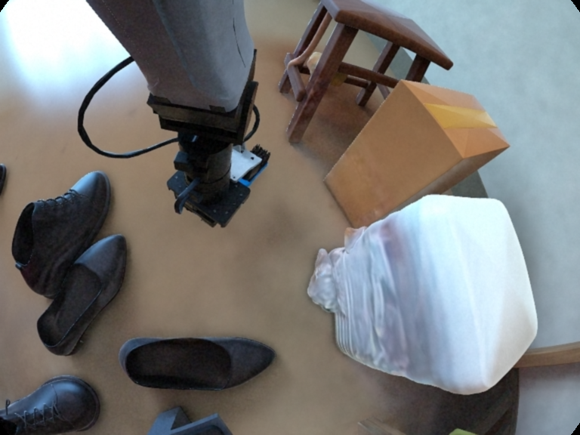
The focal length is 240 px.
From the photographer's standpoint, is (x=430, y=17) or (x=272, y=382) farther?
(x=430, y=17)

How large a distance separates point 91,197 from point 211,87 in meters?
0.39

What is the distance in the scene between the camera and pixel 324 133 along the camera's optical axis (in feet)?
2.00

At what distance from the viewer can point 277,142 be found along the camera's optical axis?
553mm

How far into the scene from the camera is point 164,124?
0.19 meters

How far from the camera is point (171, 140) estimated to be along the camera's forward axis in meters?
0.32

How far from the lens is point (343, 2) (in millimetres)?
315

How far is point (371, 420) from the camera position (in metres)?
0.35

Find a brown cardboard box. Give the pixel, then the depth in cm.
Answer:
(420, 128), 29.2 cm

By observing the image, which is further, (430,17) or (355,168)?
(430,17)

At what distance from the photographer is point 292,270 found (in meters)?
0.45

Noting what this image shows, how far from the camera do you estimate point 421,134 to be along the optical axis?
0.968ft

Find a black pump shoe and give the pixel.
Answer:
[157, 361]

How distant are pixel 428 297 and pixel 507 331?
0.10 m

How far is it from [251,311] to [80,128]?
0.37 m

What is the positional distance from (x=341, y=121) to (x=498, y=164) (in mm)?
490

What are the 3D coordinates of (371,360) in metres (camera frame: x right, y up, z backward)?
(0.111, -0.194, -0.280)

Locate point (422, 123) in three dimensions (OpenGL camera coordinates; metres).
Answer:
(0.182, 0.129, -0.285)

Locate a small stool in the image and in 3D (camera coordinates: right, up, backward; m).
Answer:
(353,18), at (0.104, 0.325, -0.298)

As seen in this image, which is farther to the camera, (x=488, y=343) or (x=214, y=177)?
(x=214, y=177)

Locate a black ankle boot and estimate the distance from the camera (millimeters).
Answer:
[75, 223], 305 millimeters
